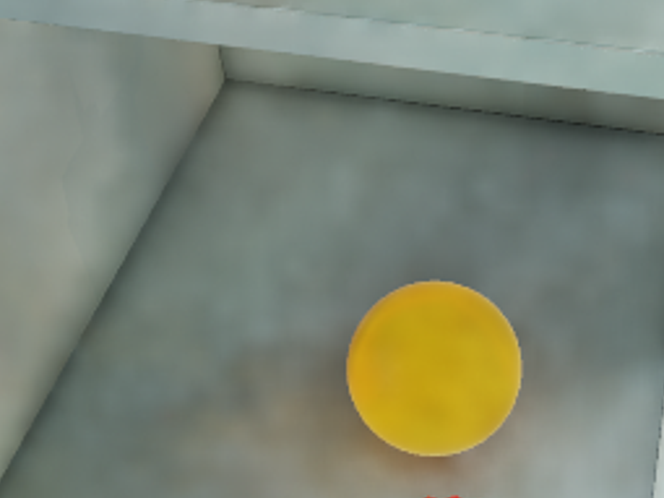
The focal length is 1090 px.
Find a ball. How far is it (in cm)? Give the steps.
Position in the image: (412, 387)
Edges: (346, 368), (520, 368)
Size in the image = 520 - 346 = 174 px
Real size ≈ 6.1 cm
Distance = focal length · real size / size in the image = 1090 · 6.1 / 174 = 38.2 cm
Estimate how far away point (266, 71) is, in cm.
54.8
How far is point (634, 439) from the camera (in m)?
0.414
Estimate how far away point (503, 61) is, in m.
0.177
